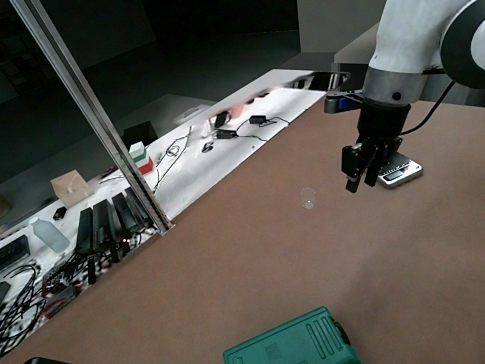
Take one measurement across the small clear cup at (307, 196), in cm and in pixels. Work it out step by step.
Real size ~ 7.5 cm
Edges: (307, 187), (307, 209)
Apparent size = 209 - 187 = 22 px
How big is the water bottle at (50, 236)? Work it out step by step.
Real size ~ 16.1 cm
Edges: (32, 218), (64, 249)
Apparent size = sqrt((64 - 32)**2 + (249 - 218)**2) = 45 px
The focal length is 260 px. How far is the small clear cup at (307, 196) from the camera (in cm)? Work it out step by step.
Distance from the camera = focal length * real size / apparent size = 260 * 7.5 / 22 = 88.6 cm
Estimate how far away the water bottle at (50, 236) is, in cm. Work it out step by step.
Distance from the camera = focal length * real size / apparent size = 260 * 16.1 / 45 = 93.0 cm
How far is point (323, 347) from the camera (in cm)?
49.6
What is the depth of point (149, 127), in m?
2.038
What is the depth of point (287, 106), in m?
1.525
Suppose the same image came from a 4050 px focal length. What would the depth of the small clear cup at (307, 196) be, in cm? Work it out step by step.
Distance from the camera = focal length * real size / apparent size = 4050 * 7.5 / 22 = 1380.7 cm
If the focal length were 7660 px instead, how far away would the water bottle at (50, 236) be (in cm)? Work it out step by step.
Distance from the camera = focal length * real size / apparent size = 7660 * 16.1 / 45 = 2740.6 cm
